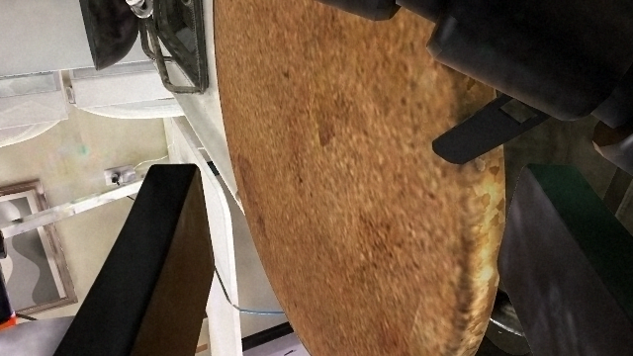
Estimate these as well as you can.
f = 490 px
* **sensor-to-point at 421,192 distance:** 4.2 inches
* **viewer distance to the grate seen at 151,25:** 18.1 inches
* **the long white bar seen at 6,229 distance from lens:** 52.6 inches
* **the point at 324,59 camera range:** 5.3 inches
